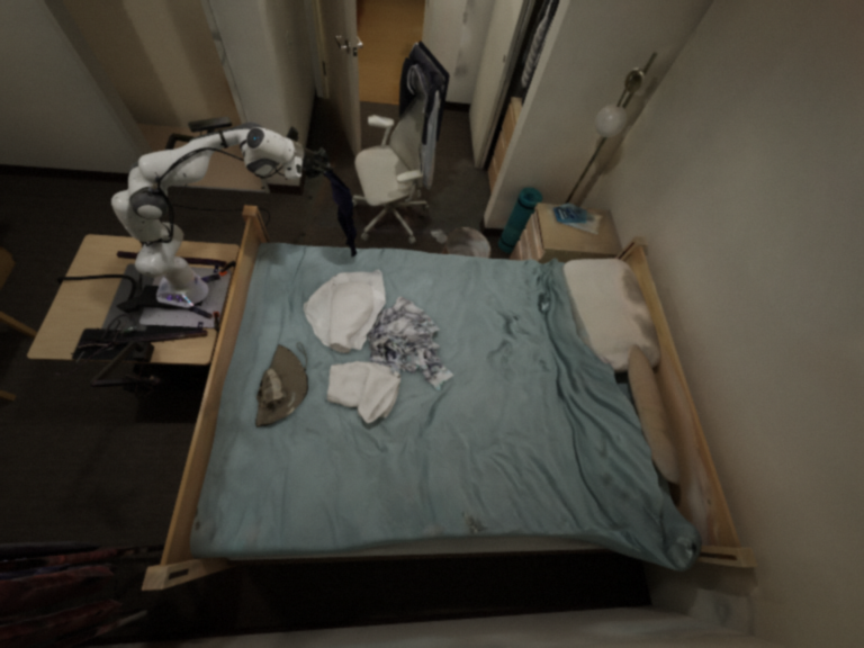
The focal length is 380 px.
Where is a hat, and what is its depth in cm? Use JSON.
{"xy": [277, 389], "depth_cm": 166.7}
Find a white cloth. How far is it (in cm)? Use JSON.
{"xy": [345, 307], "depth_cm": 186.5}
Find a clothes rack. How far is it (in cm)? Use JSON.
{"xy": [25, 586], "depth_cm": 116.1}
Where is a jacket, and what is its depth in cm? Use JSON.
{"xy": [429, 63], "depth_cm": 227.2}
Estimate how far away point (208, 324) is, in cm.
187.0
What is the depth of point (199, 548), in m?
1.428
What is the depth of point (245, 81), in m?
2.433
